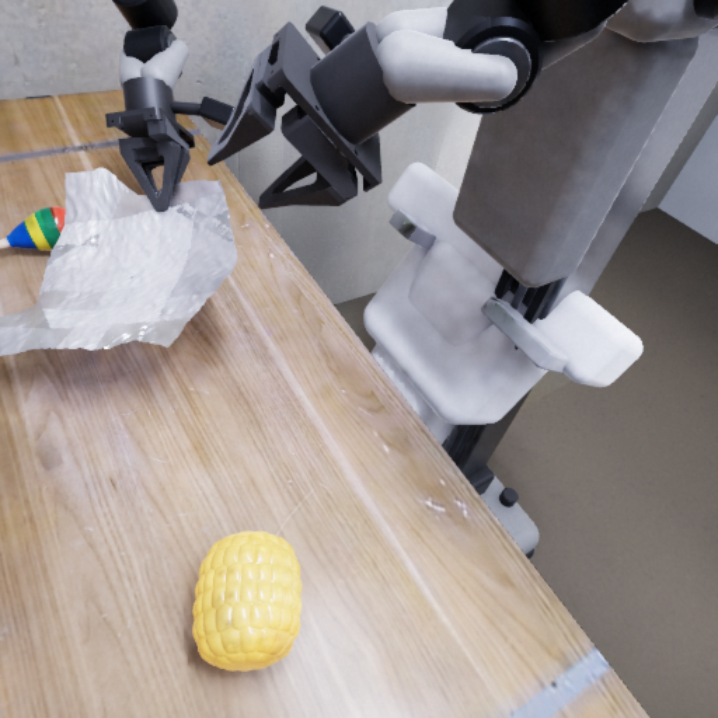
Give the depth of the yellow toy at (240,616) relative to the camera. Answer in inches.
Approximately 15 inches

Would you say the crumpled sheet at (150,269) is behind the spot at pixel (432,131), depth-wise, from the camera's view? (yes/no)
No

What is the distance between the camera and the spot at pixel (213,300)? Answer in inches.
Approximately 28 inches

